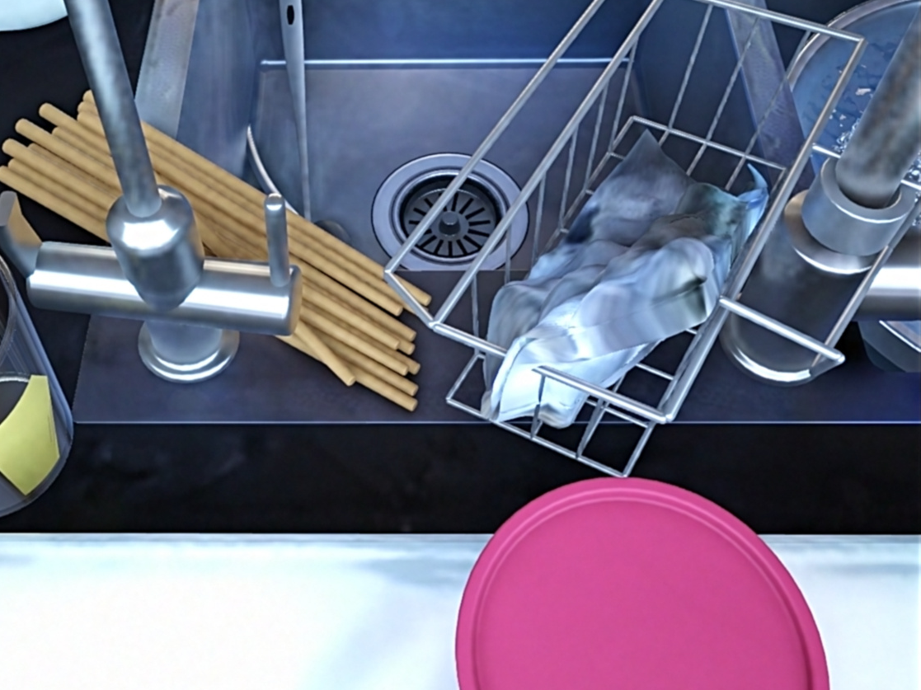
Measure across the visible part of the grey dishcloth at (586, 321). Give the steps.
Actual size: about 12.3 cm
Opposite edges: (494, 422), (712, 184)
Size in pixels = sqrt((712 - 494)^2 + (422 - 184)^2) = 323 px
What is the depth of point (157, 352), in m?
0.469
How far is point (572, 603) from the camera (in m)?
0.264
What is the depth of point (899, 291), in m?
0.413
